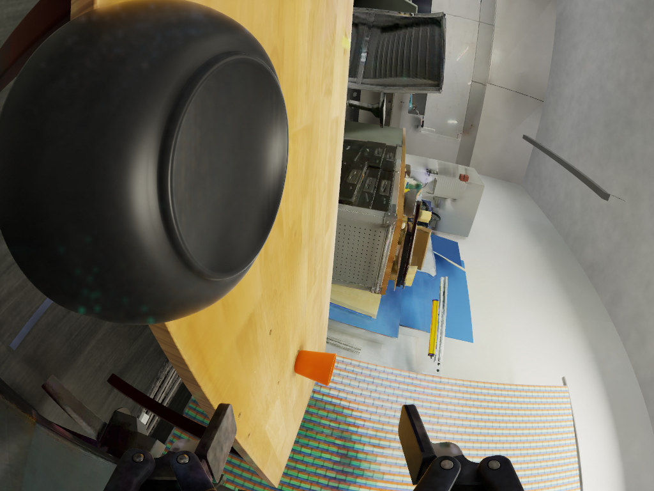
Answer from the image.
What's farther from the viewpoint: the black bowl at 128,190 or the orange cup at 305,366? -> the orange cup
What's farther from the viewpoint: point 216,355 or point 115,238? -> point 216,355
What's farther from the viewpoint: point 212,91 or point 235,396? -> point 235,396
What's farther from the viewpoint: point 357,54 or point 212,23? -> point 357,54
